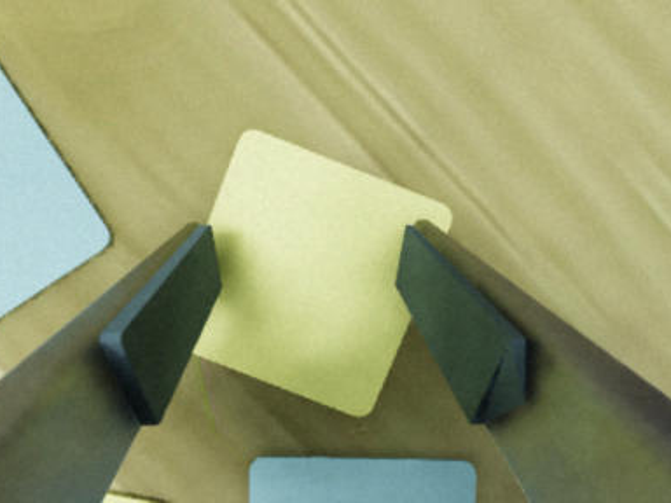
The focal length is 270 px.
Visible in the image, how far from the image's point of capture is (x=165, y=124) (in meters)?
0.081

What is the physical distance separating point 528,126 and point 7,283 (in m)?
0.181

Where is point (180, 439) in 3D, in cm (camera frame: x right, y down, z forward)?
(-5.6, 6.6, 8.7)

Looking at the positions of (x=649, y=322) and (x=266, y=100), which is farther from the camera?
(x=649, y=322)

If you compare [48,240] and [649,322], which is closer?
[48,240]

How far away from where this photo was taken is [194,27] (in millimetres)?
81

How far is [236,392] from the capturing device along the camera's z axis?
0.292ft

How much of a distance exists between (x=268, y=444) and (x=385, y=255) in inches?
3.06

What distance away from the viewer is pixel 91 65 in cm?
7.6

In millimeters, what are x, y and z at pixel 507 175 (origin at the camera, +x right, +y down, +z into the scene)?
(55, -25, 98)

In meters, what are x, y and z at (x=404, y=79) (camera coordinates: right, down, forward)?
(0.021, -0.056, 0.091)

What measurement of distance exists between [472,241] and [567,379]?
0.218ft

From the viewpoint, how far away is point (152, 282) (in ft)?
0.145

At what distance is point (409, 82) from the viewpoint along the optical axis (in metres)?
0.092

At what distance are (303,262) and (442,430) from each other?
7.7 cm

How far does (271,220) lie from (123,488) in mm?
109

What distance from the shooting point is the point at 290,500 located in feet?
0.301

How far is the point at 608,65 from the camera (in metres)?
0.101

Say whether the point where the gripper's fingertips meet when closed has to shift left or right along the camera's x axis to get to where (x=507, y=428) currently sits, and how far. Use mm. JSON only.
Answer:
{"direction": "right", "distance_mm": 35}

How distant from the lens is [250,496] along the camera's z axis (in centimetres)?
9.0

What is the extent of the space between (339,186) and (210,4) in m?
0.072

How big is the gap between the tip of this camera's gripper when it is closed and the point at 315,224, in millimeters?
14

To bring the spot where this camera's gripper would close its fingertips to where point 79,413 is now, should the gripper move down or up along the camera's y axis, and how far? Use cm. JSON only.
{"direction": "down", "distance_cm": 1.9}

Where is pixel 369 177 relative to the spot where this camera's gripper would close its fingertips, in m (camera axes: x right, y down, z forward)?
(0.019, -0.026, 0.010)
